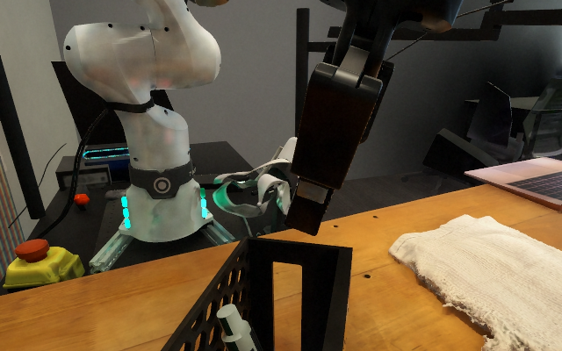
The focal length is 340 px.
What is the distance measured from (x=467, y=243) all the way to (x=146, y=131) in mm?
533

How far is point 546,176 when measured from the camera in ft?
2.418

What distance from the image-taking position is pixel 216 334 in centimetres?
20.4

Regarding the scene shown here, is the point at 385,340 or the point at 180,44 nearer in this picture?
the point at 385,340

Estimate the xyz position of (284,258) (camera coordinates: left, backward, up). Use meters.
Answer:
(-0.002, -0.243, -0.060)

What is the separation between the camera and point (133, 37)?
21.09 inches

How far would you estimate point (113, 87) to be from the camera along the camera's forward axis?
542mm

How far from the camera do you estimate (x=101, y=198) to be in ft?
3.143

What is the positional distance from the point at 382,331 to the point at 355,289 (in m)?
0.066

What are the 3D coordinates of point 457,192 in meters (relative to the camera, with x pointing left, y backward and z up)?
(-0.357, -0.680, -0.035)

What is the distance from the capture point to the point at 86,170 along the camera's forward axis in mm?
1014

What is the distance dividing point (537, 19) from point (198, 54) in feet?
1.883

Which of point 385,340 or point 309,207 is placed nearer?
point 309,207

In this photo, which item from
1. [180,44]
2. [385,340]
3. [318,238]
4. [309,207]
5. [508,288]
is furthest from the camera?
[180,44]

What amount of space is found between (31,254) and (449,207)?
27.71 inches

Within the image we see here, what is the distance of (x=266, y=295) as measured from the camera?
0.258 meters

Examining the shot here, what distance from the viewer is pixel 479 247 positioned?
0.449 m
